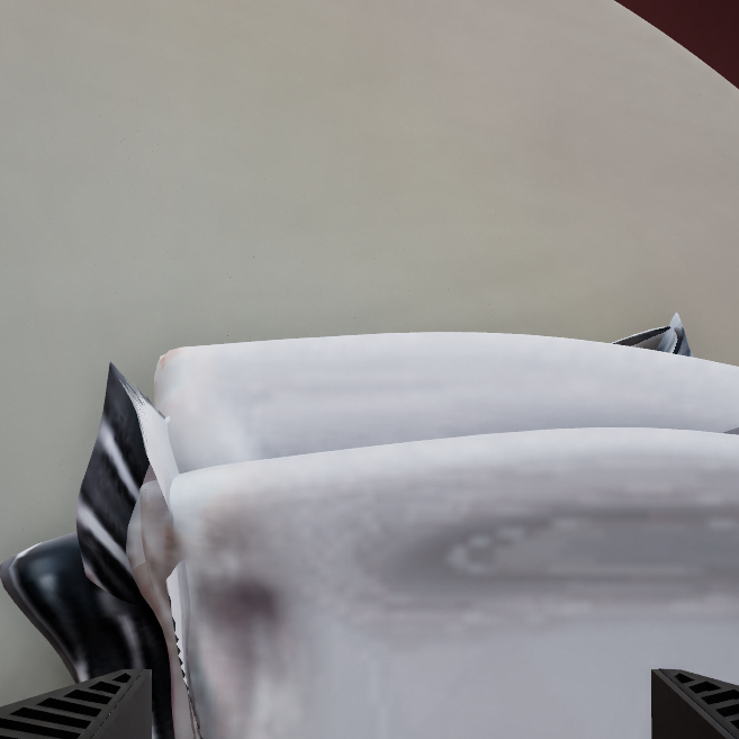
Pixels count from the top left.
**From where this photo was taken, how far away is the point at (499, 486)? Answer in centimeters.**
26.2

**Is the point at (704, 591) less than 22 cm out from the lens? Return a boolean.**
False

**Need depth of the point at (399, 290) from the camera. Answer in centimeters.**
37.0

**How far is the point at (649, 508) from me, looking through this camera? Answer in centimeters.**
27.0

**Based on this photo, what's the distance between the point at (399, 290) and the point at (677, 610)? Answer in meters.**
0.146

